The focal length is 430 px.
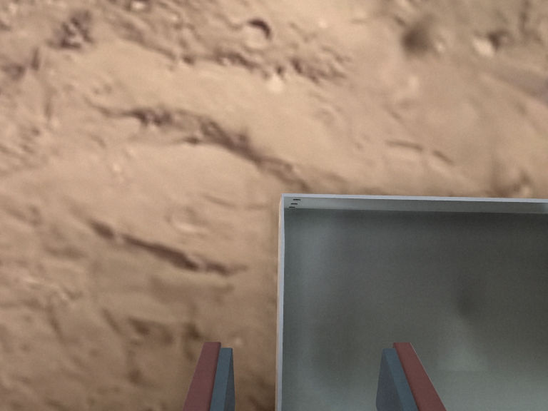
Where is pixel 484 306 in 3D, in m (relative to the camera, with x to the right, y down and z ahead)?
(0.086, 0.041, 0.174)

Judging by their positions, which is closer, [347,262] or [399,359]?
[399,359]

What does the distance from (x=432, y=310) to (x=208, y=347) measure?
105 mm

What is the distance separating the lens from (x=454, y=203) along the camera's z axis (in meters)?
0.138

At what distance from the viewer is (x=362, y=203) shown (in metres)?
0.146

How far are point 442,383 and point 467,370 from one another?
1.1 cm

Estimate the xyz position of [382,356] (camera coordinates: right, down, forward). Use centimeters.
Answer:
(2.7, 3.8, 10.7)

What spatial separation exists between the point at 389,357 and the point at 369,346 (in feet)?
0.238

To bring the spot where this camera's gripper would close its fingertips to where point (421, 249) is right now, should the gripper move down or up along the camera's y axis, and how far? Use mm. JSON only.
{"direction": "up", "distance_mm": 26}

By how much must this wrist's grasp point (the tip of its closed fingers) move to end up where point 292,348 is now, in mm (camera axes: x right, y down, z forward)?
(-1, 13, 61)

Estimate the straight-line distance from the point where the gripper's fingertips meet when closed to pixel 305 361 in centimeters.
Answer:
6.4

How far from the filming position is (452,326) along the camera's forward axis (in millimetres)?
173

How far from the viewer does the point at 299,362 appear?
172 mm

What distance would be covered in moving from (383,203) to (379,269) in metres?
0.041

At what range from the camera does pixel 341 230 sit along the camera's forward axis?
0.578 feet

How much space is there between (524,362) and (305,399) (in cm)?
8.9

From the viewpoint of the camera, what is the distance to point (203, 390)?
0.306 feet

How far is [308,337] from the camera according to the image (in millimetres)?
173

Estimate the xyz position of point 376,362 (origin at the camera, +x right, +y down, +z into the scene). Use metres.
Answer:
(0.041, 0.063, 0.172)

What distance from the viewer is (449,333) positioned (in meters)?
0.173

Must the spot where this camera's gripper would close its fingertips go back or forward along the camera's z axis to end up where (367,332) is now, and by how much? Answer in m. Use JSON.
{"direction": "forward", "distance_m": 0.062}

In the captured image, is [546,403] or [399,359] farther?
[546,403]

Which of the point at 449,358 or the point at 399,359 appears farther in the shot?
the point at 449,358

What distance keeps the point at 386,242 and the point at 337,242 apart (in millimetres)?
20

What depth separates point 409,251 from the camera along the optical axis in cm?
17.6
